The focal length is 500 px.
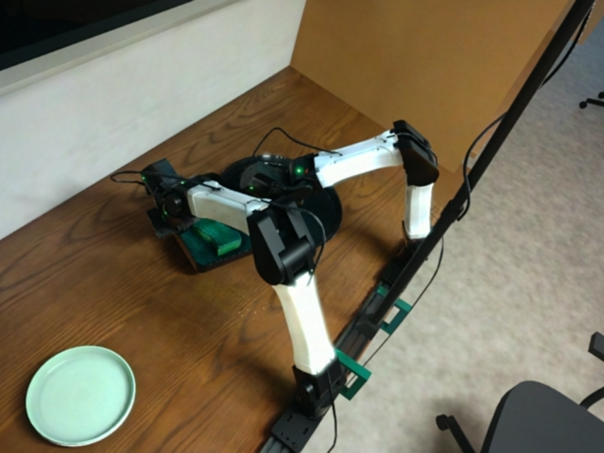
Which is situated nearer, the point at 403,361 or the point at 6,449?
the point at 6,449

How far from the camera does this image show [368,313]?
1.242 meters

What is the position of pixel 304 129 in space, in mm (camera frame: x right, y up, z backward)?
(10, 325, -1682)

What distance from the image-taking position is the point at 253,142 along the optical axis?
61.88 inches

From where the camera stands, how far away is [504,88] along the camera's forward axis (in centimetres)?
148.5

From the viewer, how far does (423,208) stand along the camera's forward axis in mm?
1171

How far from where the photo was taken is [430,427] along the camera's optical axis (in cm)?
191.6

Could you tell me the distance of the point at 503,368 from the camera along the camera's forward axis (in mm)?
2181

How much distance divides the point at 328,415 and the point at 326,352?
40.00 inches

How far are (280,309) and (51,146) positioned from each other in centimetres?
63.0

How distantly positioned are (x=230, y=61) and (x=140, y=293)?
2.539 ft

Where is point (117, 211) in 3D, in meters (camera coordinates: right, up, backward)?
(-0.462, 0.038, -1.269)

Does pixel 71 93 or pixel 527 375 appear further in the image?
pixel 527 375

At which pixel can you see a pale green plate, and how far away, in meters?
(72,387), 0.956 meters

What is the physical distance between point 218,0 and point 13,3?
564 millimetres

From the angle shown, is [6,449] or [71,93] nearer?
[6,449]

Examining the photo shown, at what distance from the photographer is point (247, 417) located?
1.022 meters

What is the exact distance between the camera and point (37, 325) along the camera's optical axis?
103.2cm
